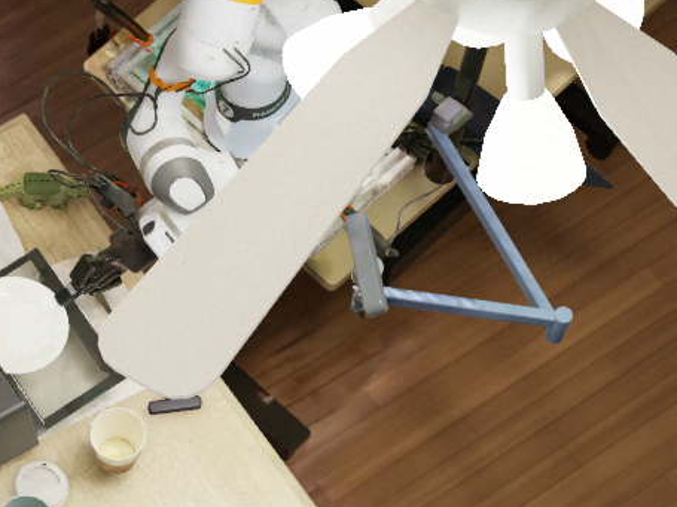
Grasp planning: width of the paper cup at <107, 439>?
A: 0.4 feet
B: 1.0 feet
C: 0.3 feet
D: 0.6 feet
C
What distance separates the paper cup at <107, 439> from the camera?
A: 28.5 feet
B: 18.3 feet
C: 11.8 feet
D: 44.4 feet
C
